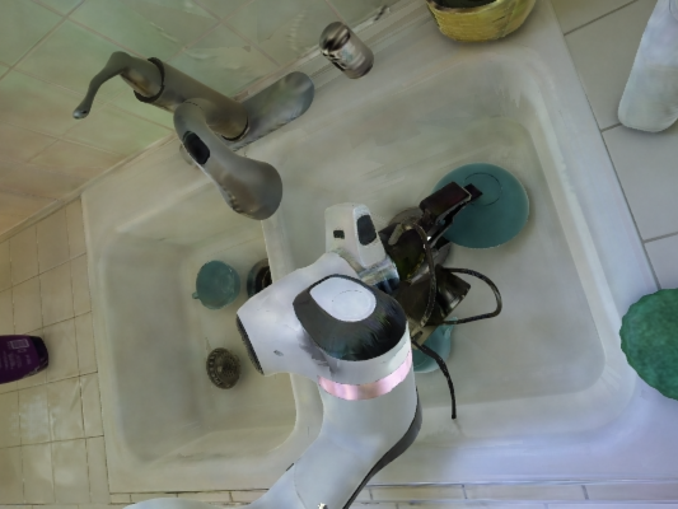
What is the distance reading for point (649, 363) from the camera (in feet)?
1.069

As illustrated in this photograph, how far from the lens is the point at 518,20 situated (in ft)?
1.336

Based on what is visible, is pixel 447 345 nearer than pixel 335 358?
No

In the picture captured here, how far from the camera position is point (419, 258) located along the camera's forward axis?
1.543 ft

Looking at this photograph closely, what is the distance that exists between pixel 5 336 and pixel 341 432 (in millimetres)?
760

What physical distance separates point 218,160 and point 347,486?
30.4cm

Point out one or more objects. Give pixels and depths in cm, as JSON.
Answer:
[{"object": "faucet spout", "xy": [255, 194], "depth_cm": 34.2}, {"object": "faucet handle", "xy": [146, 85], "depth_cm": 44.0}, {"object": "teal container", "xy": [218, 280], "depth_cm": 86.1}, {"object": "yellow container", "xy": [470, 26], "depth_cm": 40.7}, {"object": "white soap dispenser bottle", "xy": [673, 79], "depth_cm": 27.6}]

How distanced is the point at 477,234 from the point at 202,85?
1.354 feet

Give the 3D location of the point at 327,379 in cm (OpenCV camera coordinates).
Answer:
(-1.0, 10.9, 34.5)

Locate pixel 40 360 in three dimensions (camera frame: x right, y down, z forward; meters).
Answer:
(-0.584, 0.208, 0.780)

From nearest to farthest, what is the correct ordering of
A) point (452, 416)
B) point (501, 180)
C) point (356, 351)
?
point (356, 351) → point (452, 416) → point (501, 180)

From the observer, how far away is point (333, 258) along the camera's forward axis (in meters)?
0.435

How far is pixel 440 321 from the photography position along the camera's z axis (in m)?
0.431

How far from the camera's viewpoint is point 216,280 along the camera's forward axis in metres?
0.861

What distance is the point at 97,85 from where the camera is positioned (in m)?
0.391

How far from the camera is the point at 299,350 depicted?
0.353m

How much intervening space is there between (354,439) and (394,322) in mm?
126

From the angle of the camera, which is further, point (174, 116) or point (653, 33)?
point (174, 116)
